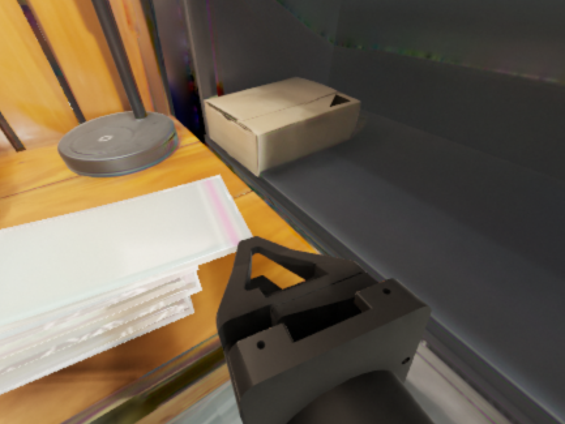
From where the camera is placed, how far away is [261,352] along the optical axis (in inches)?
2.68

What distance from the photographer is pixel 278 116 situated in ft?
1.131

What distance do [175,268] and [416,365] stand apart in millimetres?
248

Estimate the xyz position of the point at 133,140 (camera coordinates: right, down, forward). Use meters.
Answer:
(-0.210, -0.099, 0.317)

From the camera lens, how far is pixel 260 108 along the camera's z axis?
36.2 cm

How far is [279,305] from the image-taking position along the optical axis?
0.094 m

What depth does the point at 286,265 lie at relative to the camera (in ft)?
0.458

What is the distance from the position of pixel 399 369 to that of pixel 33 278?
8.39 inches

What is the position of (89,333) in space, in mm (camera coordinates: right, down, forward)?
(-128, 80, 145)

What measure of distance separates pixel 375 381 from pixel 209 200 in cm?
16.7

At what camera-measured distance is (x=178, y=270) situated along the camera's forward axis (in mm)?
157

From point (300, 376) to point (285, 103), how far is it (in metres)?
0.378

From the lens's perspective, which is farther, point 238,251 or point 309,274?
point 238,251

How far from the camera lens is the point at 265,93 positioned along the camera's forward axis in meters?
0.416

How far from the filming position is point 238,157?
37.5 centimetres

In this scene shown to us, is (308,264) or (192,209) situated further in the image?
(192,209)

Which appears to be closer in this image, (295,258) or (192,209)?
(295,258)
